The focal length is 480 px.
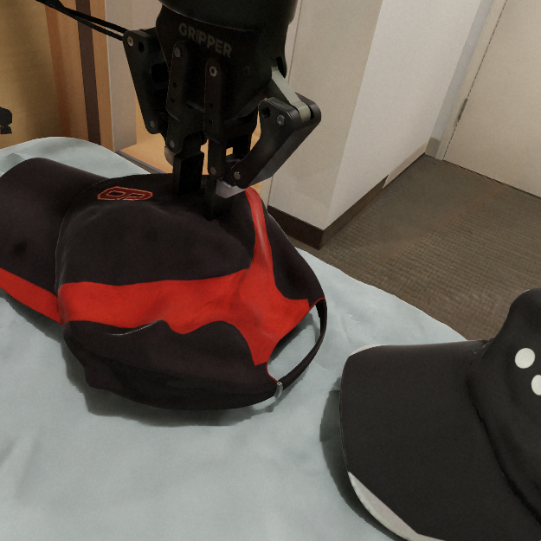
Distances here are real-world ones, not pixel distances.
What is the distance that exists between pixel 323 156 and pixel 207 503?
153.7 centimetres

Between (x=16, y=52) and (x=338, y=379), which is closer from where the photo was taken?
(x=338, y=379)

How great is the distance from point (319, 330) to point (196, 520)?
0.16 meters

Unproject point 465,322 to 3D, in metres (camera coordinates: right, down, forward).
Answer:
(0.672, 0.182, 1.662)

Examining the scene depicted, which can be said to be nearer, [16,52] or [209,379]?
[209,379]

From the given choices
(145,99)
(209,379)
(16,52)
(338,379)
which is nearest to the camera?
(209,379)

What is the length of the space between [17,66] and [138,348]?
1.367ft

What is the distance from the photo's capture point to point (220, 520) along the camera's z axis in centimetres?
25.8

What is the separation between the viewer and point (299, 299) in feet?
1.15

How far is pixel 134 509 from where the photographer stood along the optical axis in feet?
0.83

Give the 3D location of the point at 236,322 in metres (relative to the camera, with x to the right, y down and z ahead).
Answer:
(-0.021, 0.033, 0.296)

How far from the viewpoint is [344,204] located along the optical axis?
191.4cm

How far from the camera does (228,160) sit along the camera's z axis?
28.8 centimetres

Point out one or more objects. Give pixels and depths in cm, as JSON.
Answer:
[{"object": "dark grey cap", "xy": [535, 421], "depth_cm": 23.9}]

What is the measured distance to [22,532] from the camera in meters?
0.23

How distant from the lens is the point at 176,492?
0.27m

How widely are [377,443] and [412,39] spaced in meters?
1.79

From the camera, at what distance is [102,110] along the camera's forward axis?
1.994 ft
